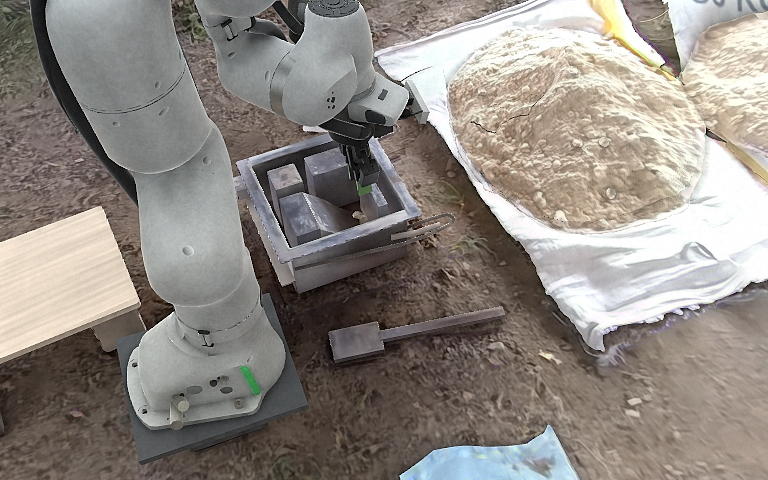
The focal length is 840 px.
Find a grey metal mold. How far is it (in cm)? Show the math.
Position in the image: (323, 233)
Edges: (320, 135), (367, 268)
Size in pixels = √((367 - 320)² + (268 - 135)²) = 141 px
Real size ≈ 25.4 cm
Depth = focal length · real size / size in pixels = 840 · 25.4 / 141 = 151.3 cm
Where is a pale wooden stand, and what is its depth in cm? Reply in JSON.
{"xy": [62, 272], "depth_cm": 130.1}
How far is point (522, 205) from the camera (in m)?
1.487
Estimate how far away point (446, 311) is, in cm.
138.9
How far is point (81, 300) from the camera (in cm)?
126.7
